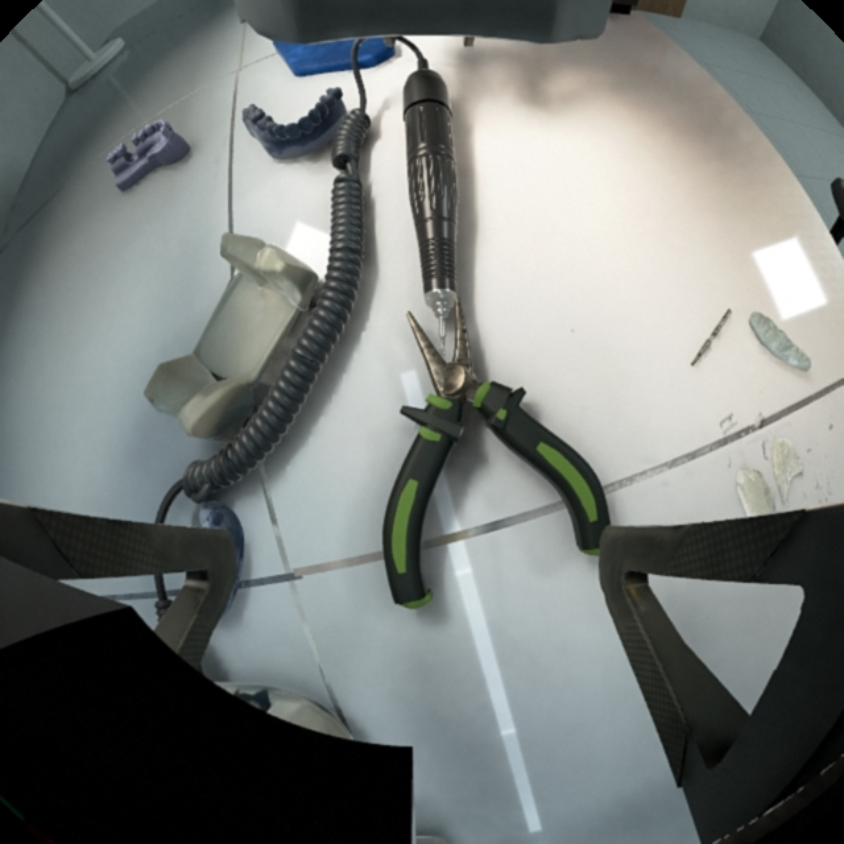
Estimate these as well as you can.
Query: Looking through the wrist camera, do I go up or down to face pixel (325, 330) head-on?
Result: up
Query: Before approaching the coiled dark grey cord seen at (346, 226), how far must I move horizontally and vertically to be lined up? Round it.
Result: left: 3 centimeters and up: 11 centimeters
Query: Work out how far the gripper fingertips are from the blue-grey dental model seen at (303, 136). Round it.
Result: 21 centimeters
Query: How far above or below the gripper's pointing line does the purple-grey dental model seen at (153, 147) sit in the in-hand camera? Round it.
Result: up: 21 centimeters
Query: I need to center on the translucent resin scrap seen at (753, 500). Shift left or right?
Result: right
